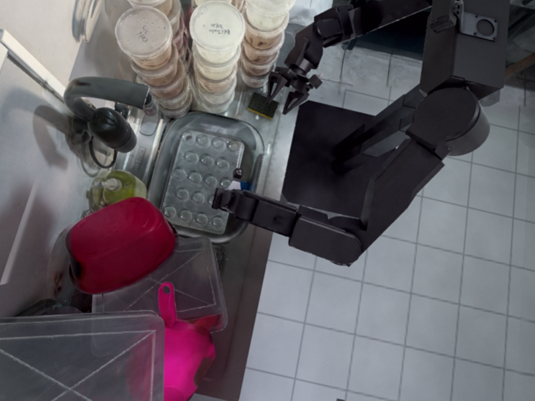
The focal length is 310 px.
* **the red plastic bowl physical width (inches):** 9.4
